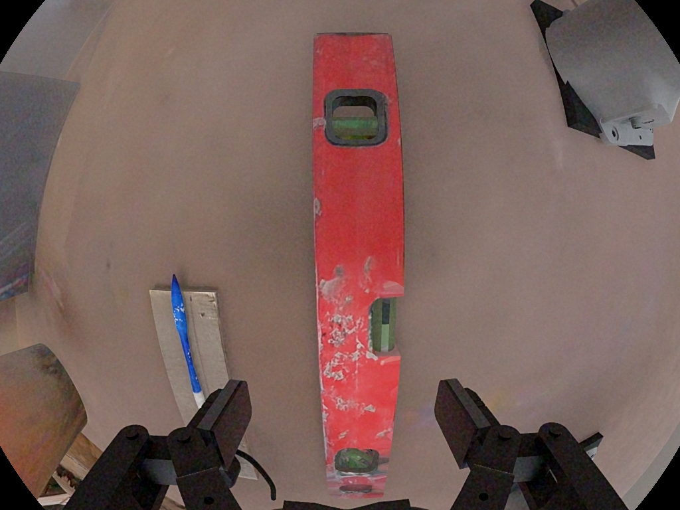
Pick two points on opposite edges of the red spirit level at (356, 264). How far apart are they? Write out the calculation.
Physical size ≈ 5.9 cm
Opposite edges: (314, 265), (404, 264)
Size in the image = √((404 - 314)² + (265 - 264)²) = 90 px
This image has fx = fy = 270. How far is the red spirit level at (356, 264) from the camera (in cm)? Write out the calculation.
Distance = focal length · physical size / size in the image = 270 · 5.9 / 90 = 17.7 cm
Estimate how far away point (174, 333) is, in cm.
20.2
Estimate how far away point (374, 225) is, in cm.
17.2
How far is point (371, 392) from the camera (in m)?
0.187
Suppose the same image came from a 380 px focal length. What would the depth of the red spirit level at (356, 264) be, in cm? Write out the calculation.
Distance = focal length · physical size / size in the image = 380 · 5.9 / 90 = 24.9 cm
